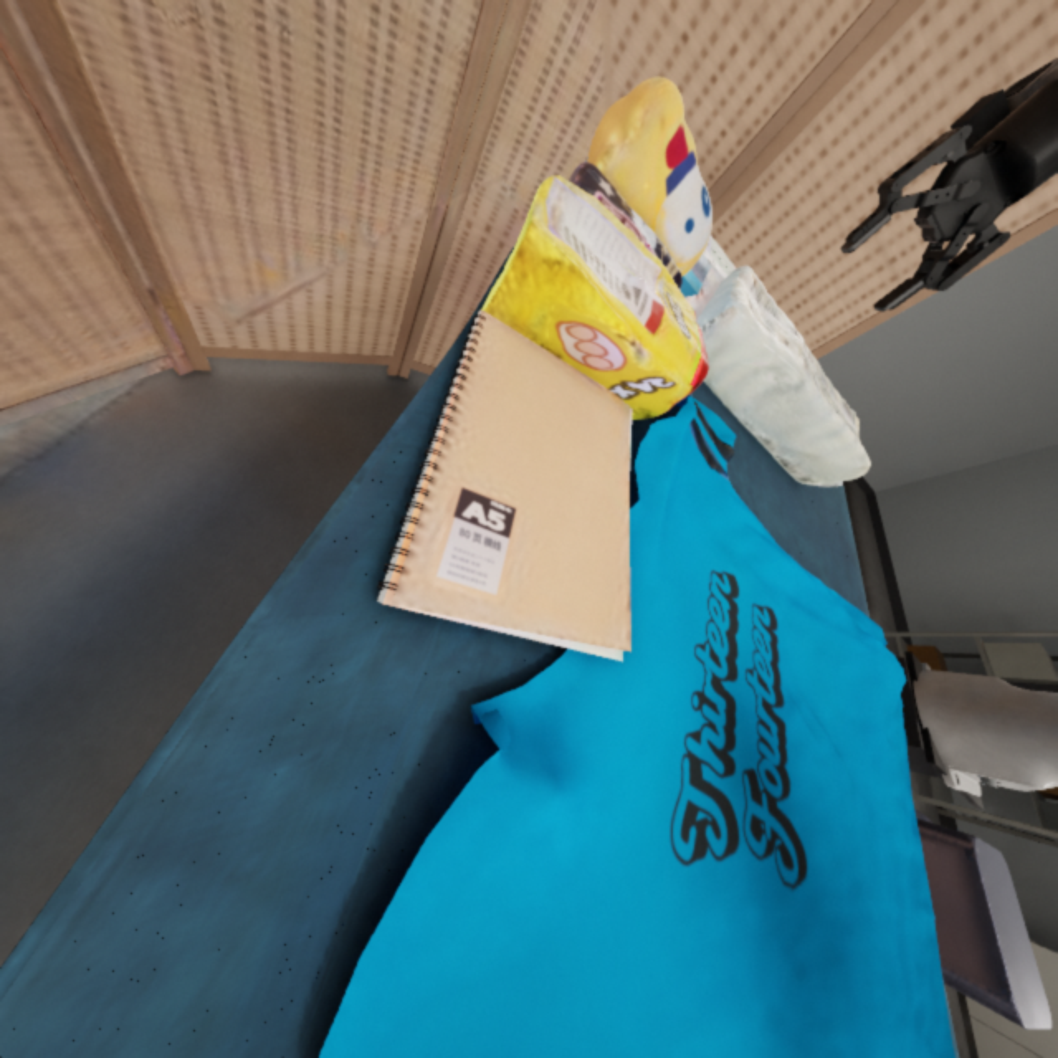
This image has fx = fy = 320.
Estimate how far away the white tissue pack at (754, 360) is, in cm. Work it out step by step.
True size ≈ 32.7 cm
Edges: (700, 289), (845, 480)
Apparent size = √((845 − 700)² + (480 − 289)²) = 240 px
Distance = focal length × true size ÷ apparent size = 320 × 32.7 ÷ 240 = 43.6 cm
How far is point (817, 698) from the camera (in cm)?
34.6
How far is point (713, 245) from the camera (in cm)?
46.6
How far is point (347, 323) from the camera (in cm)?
83.5
